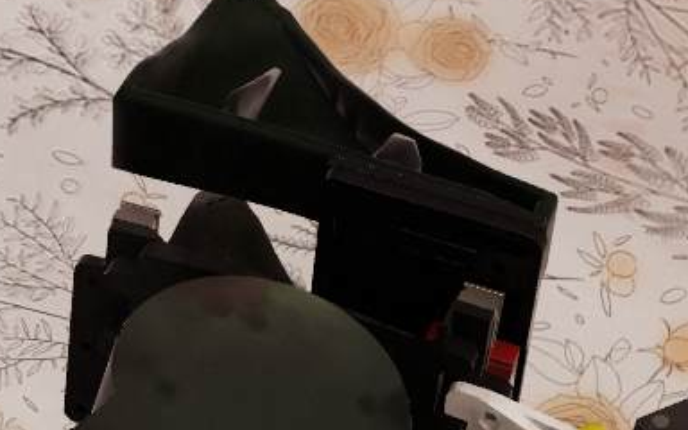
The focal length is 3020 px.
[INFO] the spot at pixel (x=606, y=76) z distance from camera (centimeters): 110.3
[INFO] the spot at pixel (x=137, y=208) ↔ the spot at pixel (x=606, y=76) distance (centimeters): 46.2
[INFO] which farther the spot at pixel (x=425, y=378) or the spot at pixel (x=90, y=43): spot at pixel (x=90, y=43)
